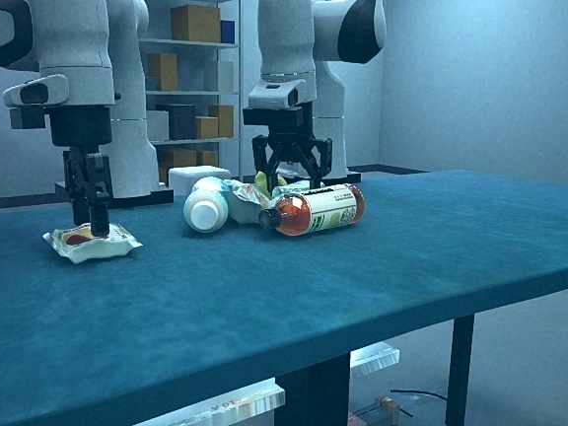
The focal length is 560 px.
**Please report the distance between the lens and the white square snack packet seen at (120, 244).**
The depth is 728 mm.

**How far does the camera sit from the tea drink bottle seen at (293, 205)?**
I'd estimate 831 mm.

**Give me the depth of the surface at (263, 183).**
Approximately 1021 mm.

